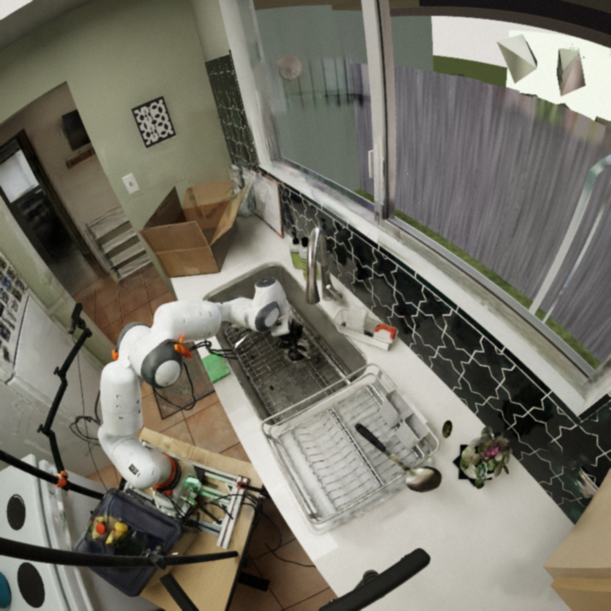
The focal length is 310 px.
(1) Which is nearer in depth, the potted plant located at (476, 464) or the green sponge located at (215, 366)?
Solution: potted plant
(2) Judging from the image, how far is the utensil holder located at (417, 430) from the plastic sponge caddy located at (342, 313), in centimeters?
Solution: 50.2
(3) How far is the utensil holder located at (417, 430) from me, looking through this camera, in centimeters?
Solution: 73.3
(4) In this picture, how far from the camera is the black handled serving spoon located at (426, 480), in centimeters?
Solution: 58.2
